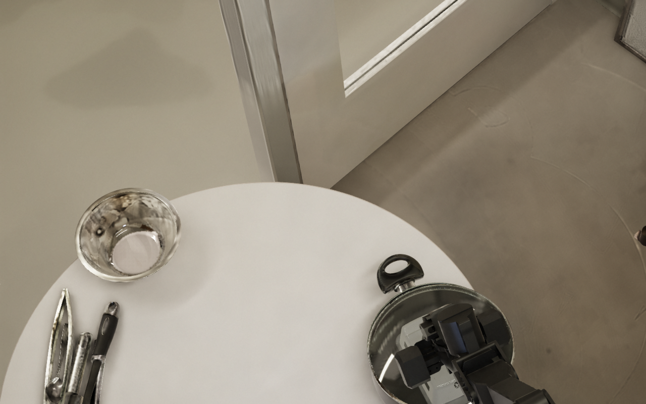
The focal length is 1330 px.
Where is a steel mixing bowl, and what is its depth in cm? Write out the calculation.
Location: (136, 225)
Opposite edges: (74, 235), (181, 235)
Apparent span = 181 - 74 = 107 px
Physical span ≈ 20.1 cm
Distance from the camera = focal length * physical span / apparent span = 1330 * 20.1 / 107 = 249.8 cm
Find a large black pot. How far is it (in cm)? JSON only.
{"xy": [389, 284], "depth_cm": 233.0}
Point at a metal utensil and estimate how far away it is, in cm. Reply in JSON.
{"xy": [53, 389], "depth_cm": 238.2}
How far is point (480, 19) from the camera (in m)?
3.39
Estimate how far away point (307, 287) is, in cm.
245.9
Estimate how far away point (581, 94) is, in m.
3.49
